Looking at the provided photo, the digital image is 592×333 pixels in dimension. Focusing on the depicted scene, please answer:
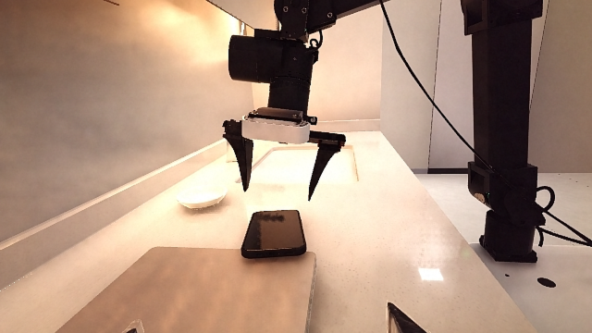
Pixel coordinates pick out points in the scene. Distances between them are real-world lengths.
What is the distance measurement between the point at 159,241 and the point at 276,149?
70.0 centimetres

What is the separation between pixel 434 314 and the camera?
0.894 feet

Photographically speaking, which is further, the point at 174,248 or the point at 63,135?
the point at 63,135

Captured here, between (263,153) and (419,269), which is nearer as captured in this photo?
(419,269)

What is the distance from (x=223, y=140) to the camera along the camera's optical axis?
0.99 metres

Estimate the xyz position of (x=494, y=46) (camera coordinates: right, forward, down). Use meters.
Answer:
(0.244, 0.340, -0.147)

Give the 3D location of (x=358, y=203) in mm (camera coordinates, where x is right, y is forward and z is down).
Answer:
(120, 533, 70)

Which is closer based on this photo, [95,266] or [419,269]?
[419,269]

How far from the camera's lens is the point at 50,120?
0.42 meters

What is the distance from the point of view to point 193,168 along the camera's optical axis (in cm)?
78.9

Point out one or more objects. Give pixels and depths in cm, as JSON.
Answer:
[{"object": "black phone", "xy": [268, 241], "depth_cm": 35.5}, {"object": "small white dish", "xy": [199, 192], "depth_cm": 60.5}]

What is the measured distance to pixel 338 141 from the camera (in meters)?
0.38

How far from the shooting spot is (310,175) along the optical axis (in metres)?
0.77

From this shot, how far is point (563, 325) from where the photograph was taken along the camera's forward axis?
30.9cm

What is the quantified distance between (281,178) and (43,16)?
0.55 metres

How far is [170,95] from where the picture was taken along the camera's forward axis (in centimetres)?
71.0

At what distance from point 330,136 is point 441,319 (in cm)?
24.2

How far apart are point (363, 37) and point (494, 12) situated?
961mm
